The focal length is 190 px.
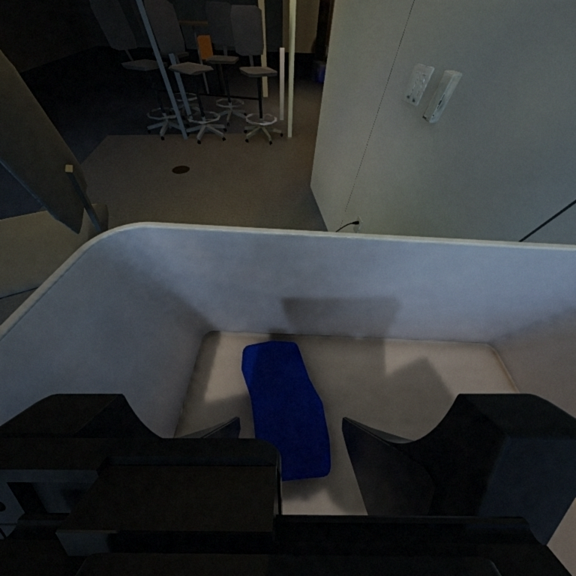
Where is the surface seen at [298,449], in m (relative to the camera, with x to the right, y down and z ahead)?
(0.008, 0.129, 0.152)

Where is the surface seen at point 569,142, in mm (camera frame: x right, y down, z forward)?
(632, -326, 426)

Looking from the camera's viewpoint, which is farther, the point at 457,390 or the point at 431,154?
the point at 431,154

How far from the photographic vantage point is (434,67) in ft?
2.32

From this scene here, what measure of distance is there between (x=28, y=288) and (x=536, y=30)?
160.1 cm

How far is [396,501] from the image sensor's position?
71 millimetres

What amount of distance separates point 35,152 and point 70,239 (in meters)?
0.32

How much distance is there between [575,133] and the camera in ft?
1.37

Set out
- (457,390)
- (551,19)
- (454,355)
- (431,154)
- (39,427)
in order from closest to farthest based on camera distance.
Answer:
(39,427) → (457,390) → (454,355) → (551,19) → (431,154)

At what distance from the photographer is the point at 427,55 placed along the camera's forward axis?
2.400 feet

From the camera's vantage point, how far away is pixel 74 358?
97 mm

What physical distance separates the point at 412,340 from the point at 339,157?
1.77 meters

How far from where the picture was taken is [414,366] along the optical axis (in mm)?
221

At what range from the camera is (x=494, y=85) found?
0.54m

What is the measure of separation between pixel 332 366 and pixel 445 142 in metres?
0.95

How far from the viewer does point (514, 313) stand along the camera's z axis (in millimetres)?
175

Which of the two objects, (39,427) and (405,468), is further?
(405,468)

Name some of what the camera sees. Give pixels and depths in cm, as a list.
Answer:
- blue sponge (265, 363): 18.9 cm
